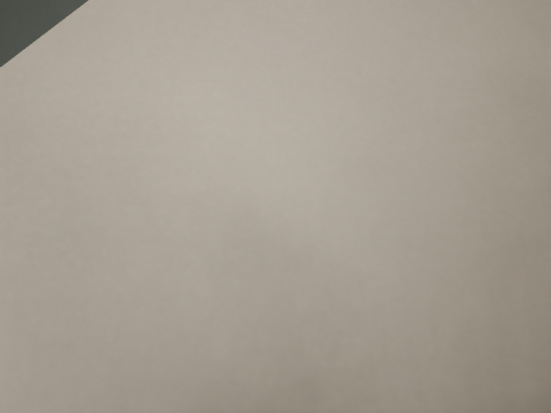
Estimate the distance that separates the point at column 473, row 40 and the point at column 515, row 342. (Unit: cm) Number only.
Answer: 13.3
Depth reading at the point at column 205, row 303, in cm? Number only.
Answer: 17.9
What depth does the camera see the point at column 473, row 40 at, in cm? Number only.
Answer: 23.4
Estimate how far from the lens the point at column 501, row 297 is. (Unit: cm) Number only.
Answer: 18.2
